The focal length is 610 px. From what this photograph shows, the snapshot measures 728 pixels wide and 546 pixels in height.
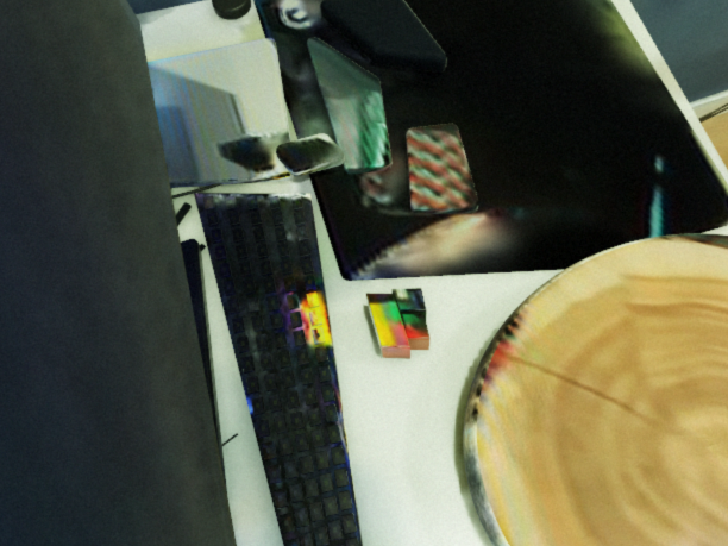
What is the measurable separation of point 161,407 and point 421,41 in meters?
0.50

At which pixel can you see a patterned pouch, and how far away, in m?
[440, 192], 0.625 m

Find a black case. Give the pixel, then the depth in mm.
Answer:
(394, 42), 698 mm

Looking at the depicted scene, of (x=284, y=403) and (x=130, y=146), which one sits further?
(x=284, y=403)

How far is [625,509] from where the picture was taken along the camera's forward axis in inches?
17.32

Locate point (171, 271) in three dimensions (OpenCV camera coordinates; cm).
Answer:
(-16.1, -0.1, 51.5)

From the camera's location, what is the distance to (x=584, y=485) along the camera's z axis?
44.9 cm

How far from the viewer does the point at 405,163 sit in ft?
2.17

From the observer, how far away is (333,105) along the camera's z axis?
68.6 cm

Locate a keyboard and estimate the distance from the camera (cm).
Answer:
(294, 370), 55.8 cm

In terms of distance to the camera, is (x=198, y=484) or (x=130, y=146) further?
(x=130, y=146)

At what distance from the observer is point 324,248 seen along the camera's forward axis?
62.7 cm

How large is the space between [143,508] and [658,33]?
125.5 cm

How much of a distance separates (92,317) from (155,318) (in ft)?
0.35

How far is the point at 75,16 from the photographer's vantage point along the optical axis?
1.511 ft

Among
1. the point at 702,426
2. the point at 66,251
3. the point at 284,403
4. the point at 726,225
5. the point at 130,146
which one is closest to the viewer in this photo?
the point at 66,251

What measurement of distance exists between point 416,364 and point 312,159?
0.781ft

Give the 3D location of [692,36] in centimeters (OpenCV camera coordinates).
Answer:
(66.2, -47.6, 123.3)

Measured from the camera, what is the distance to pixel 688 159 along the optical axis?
639 mm

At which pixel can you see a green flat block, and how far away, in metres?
(358, 125), 0.672 metres

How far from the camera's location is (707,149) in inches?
25.40
